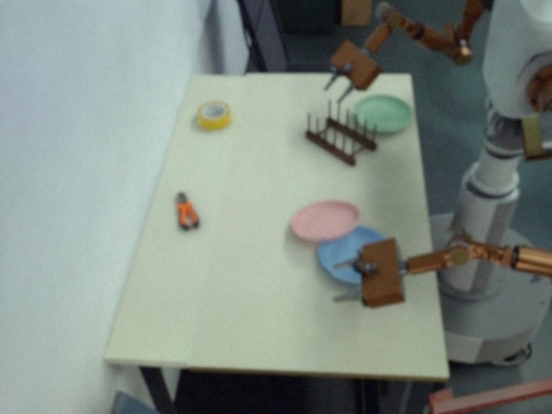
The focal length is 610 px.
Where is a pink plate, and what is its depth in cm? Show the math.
Location: (334, 215)
Endpoints: (291, 220), (358, 220)
Size in pixels = 358 - 291 = 67 px
True size ≈ 18.7 cm
Depth = focal length × true size / size in pixels = 610 × 18.7 / 67 = 170.3 cm
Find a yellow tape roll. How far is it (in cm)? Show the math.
Location: (209, 126)
Endpoints: (197, 117), (230, 114)
Size in pixels = √((230 - 197)² + (117 - 114)²) = 33 px
True size ≈ 11.2 cm
Depth = focal length × true size / size in pixels = 610 × 11.2 / 33 = 207.0 cm
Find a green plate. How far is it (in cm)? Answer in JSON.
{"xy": [370, 108], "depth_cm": 207.3}
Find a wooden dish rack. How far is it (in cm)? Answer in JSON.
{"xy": [350, 132], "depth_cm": 196.4}
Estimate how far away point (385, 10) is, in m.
1.82
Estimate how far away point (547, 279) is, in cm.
205.2
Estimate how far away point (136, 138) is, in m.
1.65
